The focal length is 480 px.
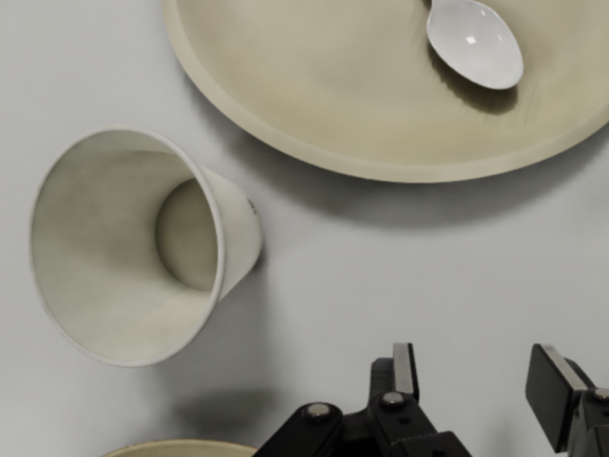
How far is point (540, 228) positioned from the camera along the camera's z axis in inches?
8.19

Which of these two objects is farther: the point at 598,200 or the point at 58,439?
the point at 58,439

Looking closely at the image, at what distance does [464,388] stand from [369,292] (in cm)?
6.8

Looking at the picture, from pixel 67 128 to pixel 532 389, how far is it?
26.3 cm

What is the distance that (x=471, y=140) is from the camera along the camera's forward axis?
0.196 meters

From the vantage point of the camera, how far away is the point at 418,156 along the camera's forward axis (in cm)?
19.4

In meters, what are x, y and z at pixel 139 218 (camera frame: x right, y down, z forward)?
(-0.078, -0.006, 0.219)

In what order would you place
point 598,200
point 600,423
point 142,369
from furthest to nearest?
1. point 142,369
2. point 598,200
3. point 600,423

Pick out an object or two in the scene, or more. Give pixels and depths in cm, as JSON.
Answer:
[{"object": "white plastic spoon", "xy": [449, 27], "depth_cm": 20.7}, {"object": "white cup", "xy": [124, 194], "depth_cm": 19.9}]

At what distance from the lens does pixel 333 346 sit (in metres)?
0.227

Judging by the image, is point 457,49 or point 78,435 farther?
point 78,435

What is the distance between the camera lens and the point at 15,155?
25.6 centimetres

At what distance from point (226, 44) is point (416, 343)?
6.69 inches

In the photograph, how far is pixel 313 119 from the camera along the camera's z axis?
20.7cm

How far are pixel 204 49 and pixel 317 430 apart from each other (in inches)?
6.95

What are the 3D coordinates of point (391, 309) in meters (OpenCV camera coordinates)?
(0.041, 0.038, 0.222)

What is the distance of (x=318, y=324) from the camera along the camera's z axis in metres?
0.228

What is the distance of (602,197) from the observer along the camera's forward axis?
0.662 ft
